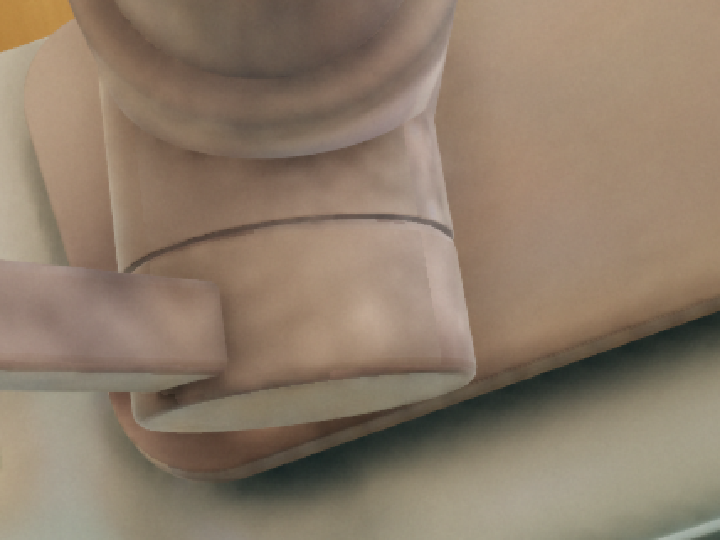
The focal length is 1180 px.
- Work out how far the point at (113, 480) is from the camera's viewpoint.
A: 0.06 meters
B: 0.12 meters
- B: 0.12 meters
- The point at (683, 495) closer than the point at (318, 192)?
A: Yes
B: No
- B: No
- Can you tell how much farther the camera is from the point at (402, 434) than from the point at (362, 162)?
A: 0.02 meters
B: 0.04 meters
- B: 0.04 meters
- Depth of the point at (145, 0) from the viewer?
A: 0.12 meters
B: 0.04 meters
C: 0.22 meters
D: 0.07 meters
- D: 0.07 meters
